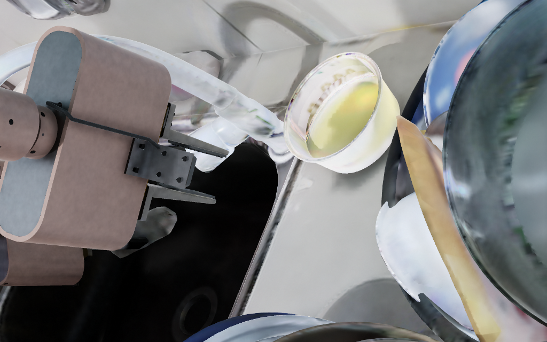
I want to know how far the small round tub @ column 341, row 95 is from the camera.
(A) 77.3 inches
(B) 37.7 inches
(B)
What depth would a depth sensor at the camera report for the surface at column 68, row 227?
(A) 27.7 inches
(B) 52.2 inches
(C) 14.7 inches
(A)
Could you estimate how far the white tap @ column 239, row 114 is from the camera?
(A) 38.7 inches
(B) 77.6 inches
(C) 19.3 inches
(A)
